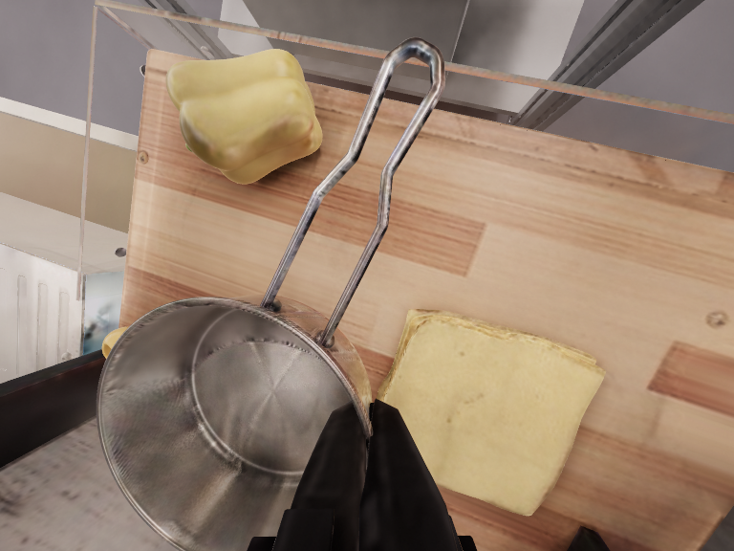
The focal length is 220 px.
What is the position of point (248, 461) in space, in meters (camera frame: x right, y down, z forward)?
(-0.057, 0.091, 0.108)

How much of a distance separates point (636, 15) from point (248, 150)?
13.66 inches

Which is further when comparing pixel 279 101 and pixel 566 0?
pixel 566 0

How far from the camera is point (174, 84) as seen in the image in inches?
3.52

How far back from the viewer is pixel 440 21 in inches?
11.90

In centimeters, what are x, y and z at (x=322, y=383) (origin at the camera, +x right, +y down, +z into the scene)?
(-1.9, 4.7, 9.7)

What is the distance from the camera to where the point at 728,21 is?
18.99 inches

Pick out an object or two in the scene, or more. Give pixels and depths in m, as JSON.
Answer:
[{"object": "yellow fabric", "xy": [507, 443], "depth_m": 0.126}, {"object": "silver metal pot", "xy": [222, 426], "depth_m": 0.107}, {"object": "yellow bell pepper", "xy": [248, 96], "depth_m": 0.092}]

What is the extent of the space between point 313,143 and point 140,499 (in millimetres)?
165

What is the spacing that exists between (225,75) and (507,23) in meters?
0.551

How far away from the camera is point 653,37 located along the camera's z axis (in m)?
0.204

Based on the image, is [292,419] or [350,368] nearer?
[350,368]

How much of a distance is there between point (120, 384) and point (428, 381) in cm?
13.6

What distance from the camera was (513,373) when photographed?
12.2 centimetres

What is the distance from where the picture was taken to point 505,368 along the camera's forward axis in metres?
0.122

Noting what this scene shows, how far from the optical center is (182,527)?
0.275 ft

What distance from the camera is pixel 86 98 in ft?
2.424

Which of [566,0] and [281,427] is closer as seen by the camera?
[281,427]
